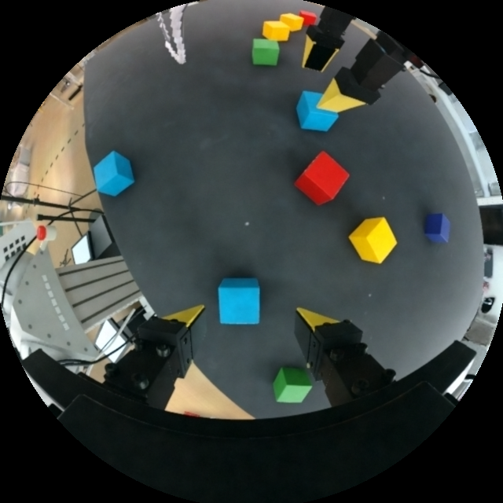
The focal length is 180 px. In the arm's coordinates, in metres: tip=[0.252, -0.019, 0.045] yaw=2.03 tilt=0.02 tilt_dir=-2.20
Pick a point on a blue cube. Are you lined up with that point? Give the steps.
Blue cube: at (243, 306)
Spot straight below the gripper: (248, 310)
Offset right in the picture ≈ -0.004 m
Offset up in the picture ≈ 0.004 m
Picture right, in the arm's axes = (cos(yaw), sin(yaw)) = (cos(2.03), sin(2.03)) = (-0.443, 0.896)
Picture up, in the arm's axes = (-sin(yaw), cos(yaw)) = (-0.896, -0.443)
Move = offset right × picture right + offset up × picture up = -0.004 × (-0.443, 0.896) + 0.004 × (-0.896, -0.443) = (-0.002, -0.005) m
New position = tip + move = (0.252, -0.019) + (-0.002, -0.005) = (0.250, -0.024) m
Length of the move = √((-0.002)² + (-0.005)²) = 0.005 m
Lined up (within 0.02 m)? 0.005 < 0.02, so yes
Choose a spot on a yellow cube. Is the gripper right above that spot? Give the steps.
Yellow cube: at (372, 246)
Spot straight below the gripper: (248, 310)
Offset right in the picture ≈ 0.106 m
Offset up in the picture ≈ 0.048 m
Picture right, in the arm's axes = (cos(yaw), sin(yaw)) = (cos(2.03), sin(2.03)) = (-0.443, 0.896)
Picture up, in the arm's axes = (-sin(yaw), cos(yaw)) = (-0.896, -0.443)
Move = offset right × picture right + offset up × picture up = 0.106 × (-0.443, 0.896) + 0.048 × (-0.896, -0.443) = (-0.090, 0.074) m
New position = tip + move = (0.252, -0.019) + (-0.090, 0.074) = (0.162, 0.055) m
Length of the move = √((-0.090)² + 0.074²) = 0.117 m
Lined up (within 0.02 m)? 0.117 ≥ 0.02, so no
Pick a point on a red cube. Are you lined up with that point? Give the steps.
Red cube: at (326, 184)
Spot straight below the gripper: (248, 310)
Offset right in the picture ≈ 0.061 m
Offset up in the picture ≈ 0.096 m
Picture right, in the arm's axes = (cos(yaw), sin(yaw)) = (cos(2.03), sin(2.03)) = (-0.443, 0.896)
Picture up, in the arm's axes = (-sin(yaw), cos(yaw)) = (-0.896, -0.443)
Move = offset right × picture right + offset up × picture up = 0.061 × (-0.443, 0.896) + 0.096 × (-0.896, -0.443) = (-0.113, 0.012) m
New position = tip + move = (0.252, -0.019) + (-0.113, 0.012) = (0.139, -0.007) m
Length of the move = √((-0.113)² + 0.012²) = 0.114 m
Lined up (within 0.02 m)? 0.114 ≥ 0.02, so no
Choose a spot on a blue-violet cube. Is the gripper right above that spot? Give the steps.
Blue-violet cube: at (435, 229)
Spot straight below the gripper: (248, 310)
Offset right in the picture ≈ 0.243 m
Offset up in the picture ≈ 0.071 m
Picture right, in the arm's axes = (cos(yaw), sin(yaw)) = (cos(2.03), sin(2.03)) = (-0.443, 0.896)
Picture up, in the arm's axes = (-sin(yaw), cos(yaw)) = (-0.896, -0.443)
Move = offset right × picture right + offset up × picture up = 0.243 × (-0.443, 0.896) + 0.071 × (-0.896, -0.443) = (-0.171, 0.186) m
New position = tip + move = (0.252, -0.019) + (-0.171, 0.186) = (0.081, 0.167) m
Length of the move = √((-0.171)² + 0.186²) = 0.253 m
Lined up (within 0.02 m)? 0.253 ≥ 0.02, so no
